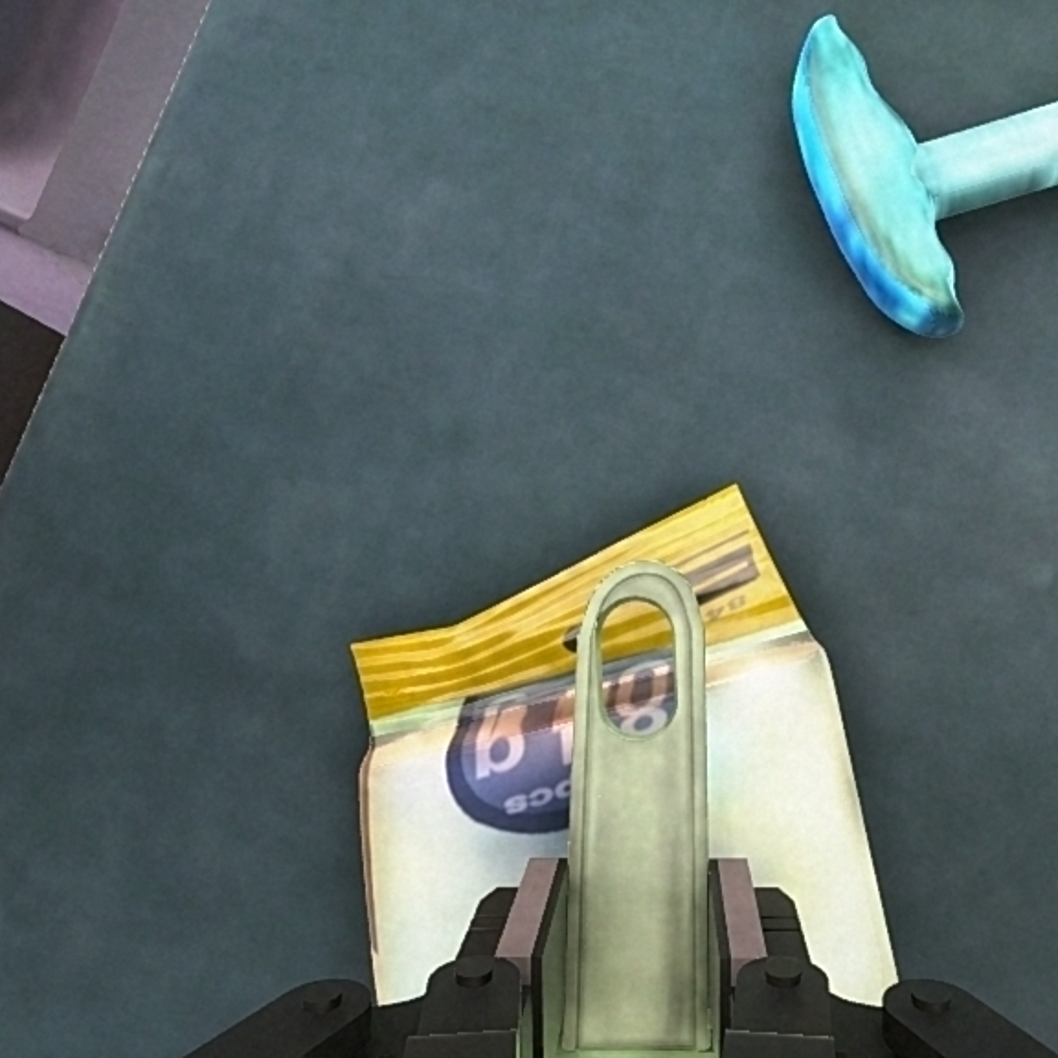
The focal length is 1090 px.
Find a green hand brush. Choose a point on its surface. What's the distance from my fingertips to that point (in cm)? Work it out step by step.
Where the fingertips would meet: pixel (637, 930), depth ≈ 18.1 cm
Green hand brush: pixel (662, 954), depth ≈ 17.8 cm
Forward = object depth − fingertip depth = 17.8 − 18.1 = -0.3 cm
Right of the fingertips ≈ 0.4 cm
Down from the fingertips ≈ 0.3 cm
Straight-line distance = √(forward² + right² + down²) = √((-0.3)² + 0.4² + 0.3²) = 0.6 cm
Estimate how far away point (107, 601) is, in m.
0.246
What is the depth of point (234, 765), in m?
0.240
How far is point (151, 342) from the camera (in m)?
0.254
